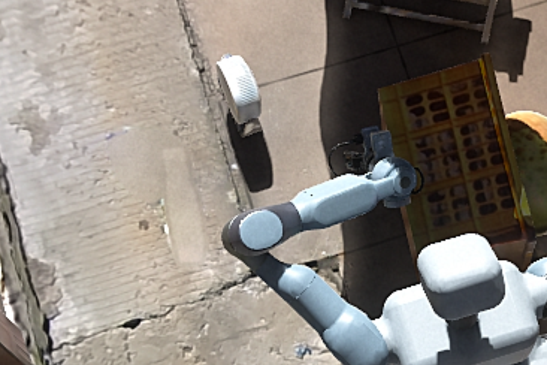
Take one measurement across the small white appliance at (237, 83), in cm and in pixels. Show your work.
Real size ≈ 21.6 cm
Edge pixels: (225, 53), (257, 131)
Size in pixels = √((257 − 225)² + (131 − 53)²) = 84 px
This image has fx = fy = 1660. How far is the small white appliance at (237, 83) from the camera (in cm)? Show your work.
Distance = focal length × real size ÷ size in pixels = 1660 × 21.6 ÷ 84 = 426.9 cm
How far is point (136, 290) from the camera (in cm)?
429.3
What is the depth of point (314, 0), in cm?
446.3
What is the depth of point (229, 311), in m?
4.282
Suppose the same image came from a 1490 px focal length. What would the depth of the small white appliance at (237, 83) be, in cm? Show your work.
Distance = focal length × real size ÷ size in pixels = 1490 × 21.6 ÷ 84 = 383.1 cm
